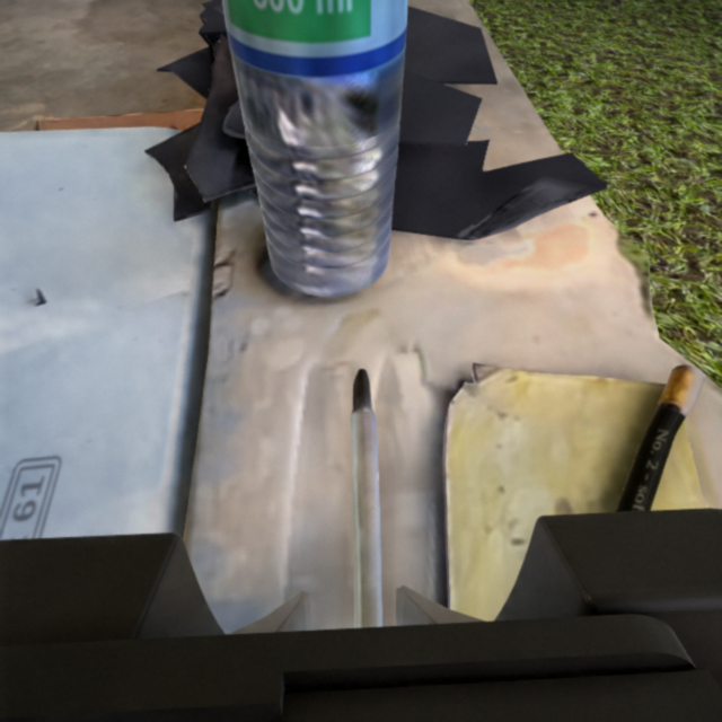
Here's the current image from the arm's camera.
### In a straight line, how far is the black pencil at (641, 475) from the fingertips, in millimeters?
Roughly 105 mm

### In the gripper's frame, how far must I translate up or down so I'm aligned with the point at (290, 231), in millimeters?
73 mm up

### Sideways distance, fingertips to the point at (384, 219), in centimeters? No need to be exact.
2 cm to the right

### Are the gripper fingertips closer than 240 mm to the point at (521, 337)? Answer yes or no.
Yes

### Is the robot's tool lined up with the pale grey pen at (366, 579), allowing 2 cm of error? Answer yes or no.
Yes

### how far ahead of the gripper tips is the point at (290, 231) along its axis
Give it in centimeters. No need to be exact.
Roughly 12 cm

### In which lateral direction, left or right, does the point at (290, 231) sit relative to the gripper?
Left

